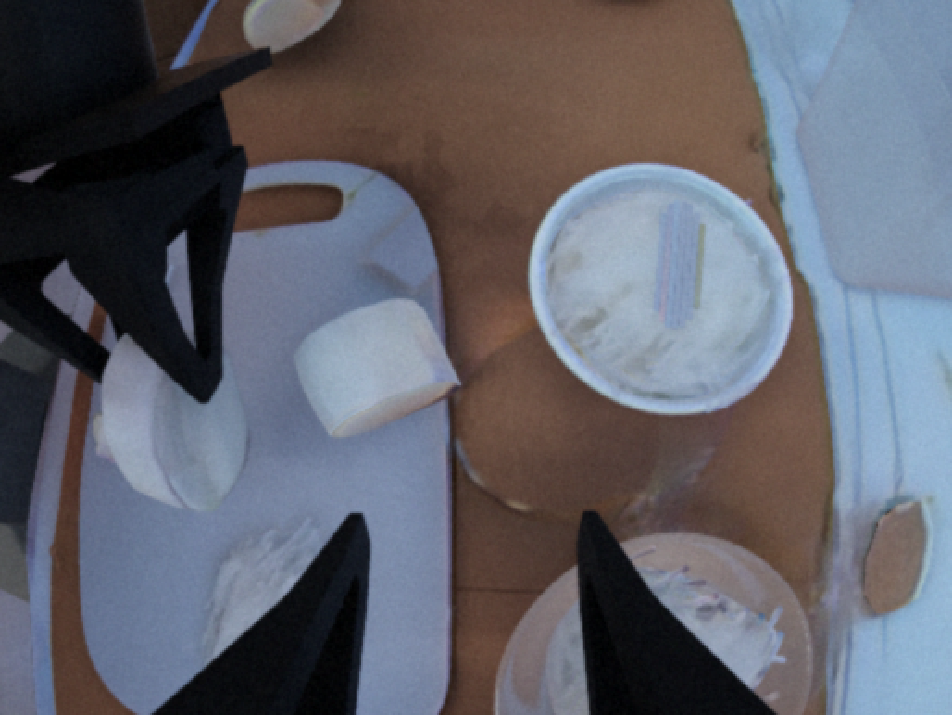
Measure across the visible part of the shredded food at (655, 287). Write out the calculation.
Physical span ~ 9.5 cm
Endpoints: (583, 209), (735, 375)
Span in pixels = sqrt((735 - 583)**2 + (375 - 209)**2) = 225 px
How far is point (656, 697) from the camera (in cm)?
6.6
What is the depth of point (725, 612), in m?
0.167
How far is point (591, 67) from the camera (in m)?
0.310
